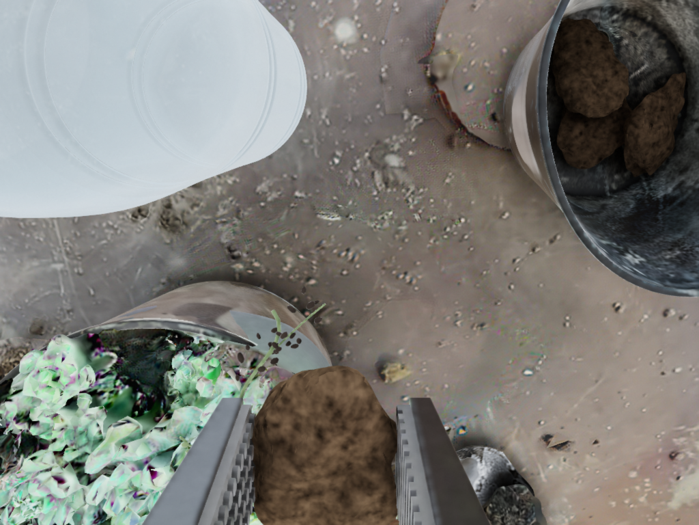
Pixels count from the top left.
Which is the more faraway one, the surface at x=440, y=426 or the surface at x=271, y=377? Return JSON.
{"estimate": "surface at x=271, y=377"}
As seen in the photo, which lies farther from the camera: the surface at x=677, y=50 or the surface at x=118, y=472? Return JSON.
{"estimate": "surface at x=677, y=50"}
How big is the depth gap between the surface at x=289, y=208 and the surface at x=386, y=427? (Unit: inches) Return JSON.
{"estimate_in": 6}
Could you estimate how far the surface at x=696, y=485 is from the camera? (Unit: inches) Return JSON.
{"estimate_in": 13}
